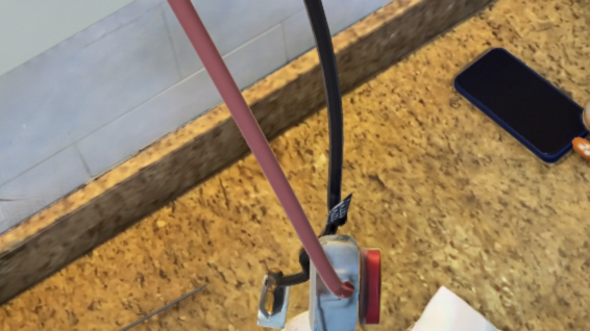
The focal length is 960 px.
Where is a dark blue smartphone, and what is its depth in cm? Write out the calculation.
Location: (508, 79)
Edges: (473, 62), (572, 141)
Size in the image = sqrt((572 - 473)^2 + (141 - 62)^2) = 127 px
True size ≈ 14.3 cm
Distance from the camera = focal length * true size / size in the image = 960 * 14.3 / 127 = 108.1 cm
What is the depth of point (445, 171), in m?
1.02
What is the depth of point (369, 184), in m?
1.02
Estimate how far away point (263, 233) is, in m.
1.00
